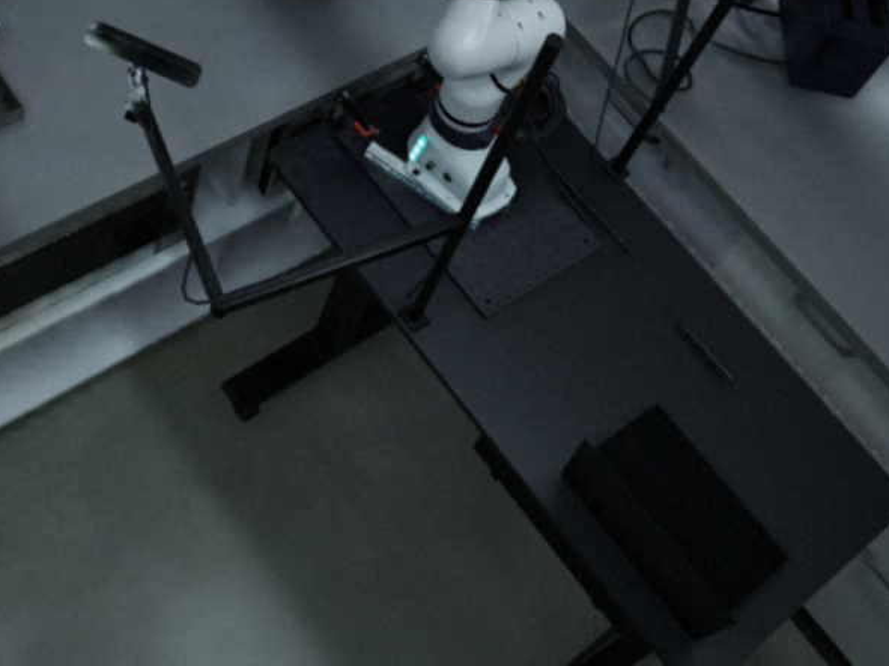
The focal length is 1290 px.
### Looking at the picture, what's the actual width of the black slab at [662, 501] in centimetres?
34 centimeters

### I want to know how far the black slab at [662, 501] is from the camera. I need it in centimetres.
219 centimeters

